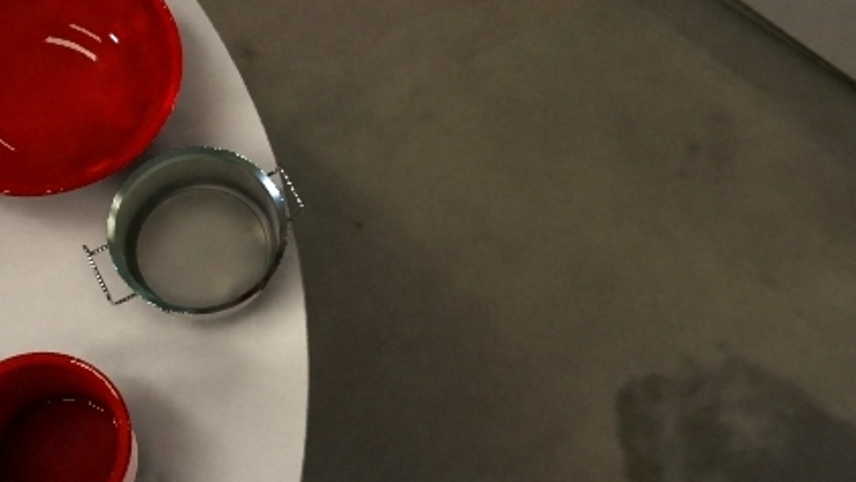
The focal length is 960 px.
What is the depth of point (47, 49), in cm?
60.1
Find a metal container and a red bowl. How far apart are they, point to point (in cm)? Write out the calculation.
Metal container: pixel (235, 233), depth ≈ 58.2 cm
Red bowl: pixel (23, 45), depth ≈ 59.8 cm
Gap across the image ≈ 17.9 cm
Depth gap = 59.8 - 58.2 = 1.6 cm
Total distance = sqrt(gap across the image^2 + depth gap^2) = sqrt(17.9^2 + 1.6^2) = 18.0 cm
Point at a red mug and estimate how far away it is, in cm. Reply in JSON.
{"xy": [23, 480], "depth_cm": 51.9}
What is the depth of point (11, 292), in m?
0.555
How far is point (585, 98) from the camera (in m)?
1.495
